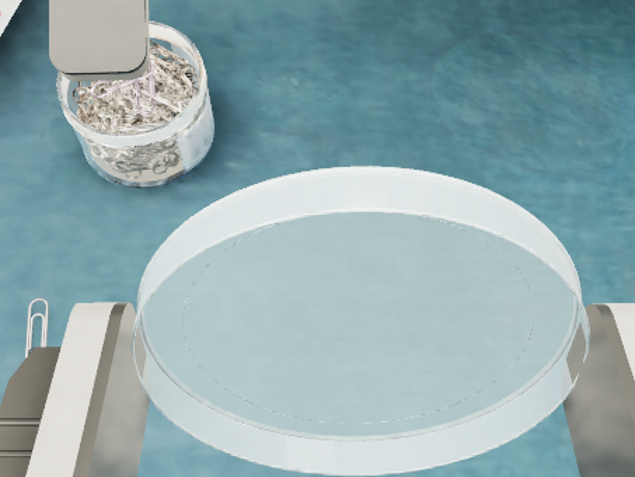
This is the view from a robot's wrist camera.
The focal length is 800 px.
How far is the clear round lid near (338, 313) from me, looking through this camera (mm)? 111 mm
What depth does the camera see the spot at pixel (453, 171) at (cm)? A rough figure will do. 34 cm
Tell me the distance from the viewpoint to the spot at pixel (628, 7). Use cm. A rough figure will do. 38 cm
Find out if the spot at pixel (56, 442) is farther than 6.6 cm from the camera yep
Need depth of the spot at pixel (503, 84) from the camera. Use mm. 362 mm
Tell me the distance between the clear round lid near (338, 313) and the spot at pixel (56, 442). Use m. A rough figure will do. 0.04 m
